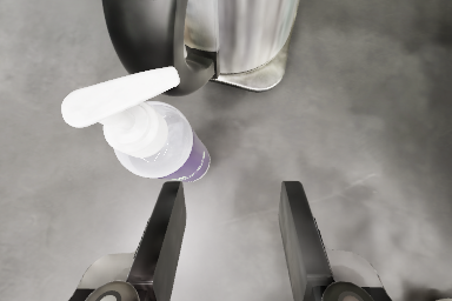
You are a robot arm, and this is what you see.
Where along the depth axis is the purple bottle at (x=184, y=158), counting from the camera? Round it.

approx. 6 inches

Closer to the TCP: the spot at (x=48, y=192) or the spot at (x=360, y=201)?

the spot at (x=360, y=201)

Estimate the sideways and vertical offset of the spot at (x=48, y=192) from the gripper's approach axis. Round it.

left by 8 inches, down by 5 inches

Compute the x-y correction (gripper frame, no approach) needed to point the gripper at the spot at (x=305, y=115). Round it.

right by 3 inches, down by 3 inches

